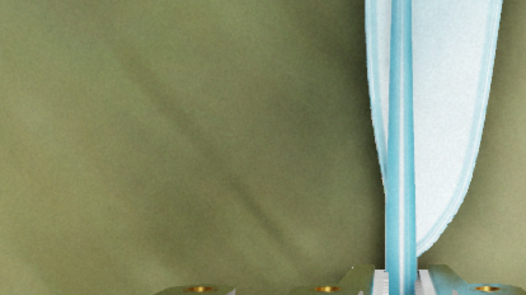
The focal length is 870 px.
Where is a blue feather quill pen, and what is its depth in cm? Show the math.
Position in the image: (419, 104)
Edge pixels: (364, 25), (496, 36)
Apparent size = sqrt((496 - 364)^2 + (36 - 25)^2) = 132 px
Real size: about 3.1 cm
Depth = focal length * real size / apparent size = 870 * 3.1 / 132 = 20.4 cm
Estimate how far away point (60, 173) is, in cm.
22.0
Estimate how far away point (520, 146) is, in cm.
22.0
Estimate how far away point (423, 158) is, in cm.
19.8
